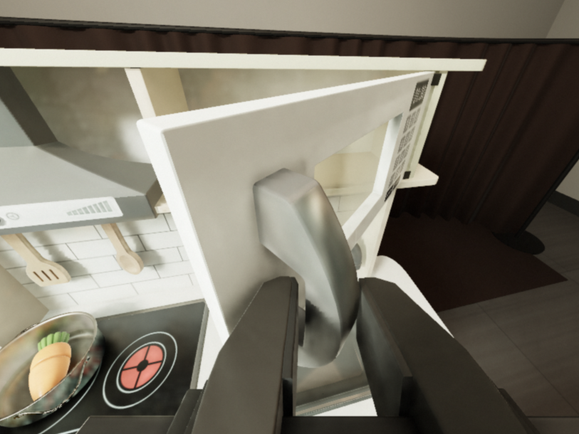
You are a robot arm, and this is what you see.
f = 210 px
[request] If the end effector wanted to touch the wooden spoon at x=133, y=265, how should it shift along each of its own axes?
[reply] 28.7 centimeters left, then 13.8 centimeters down, then 24.2 centimeters forward
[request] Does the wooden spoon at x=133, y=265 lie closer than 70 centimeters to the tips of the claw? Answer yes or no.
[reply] yes
